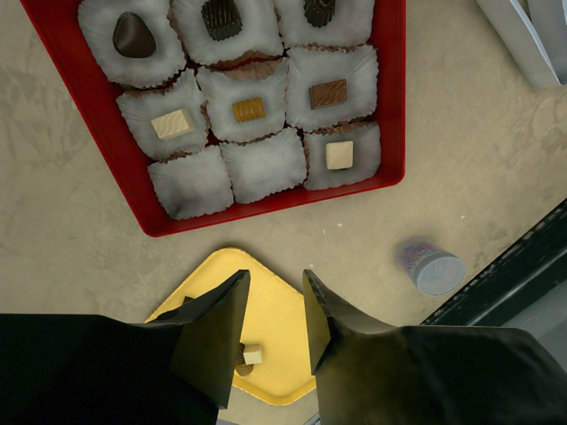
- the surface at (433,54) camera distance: 200 mm
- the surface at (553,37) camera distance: 185 mm
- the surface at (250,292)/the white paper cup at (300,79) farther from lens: the surface at (250,292)
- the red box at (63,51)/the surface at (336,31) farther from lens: the surface at (336,31)
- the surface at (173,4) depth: 164 mm
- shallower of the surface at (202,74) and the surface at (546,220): the surface at (202,74)
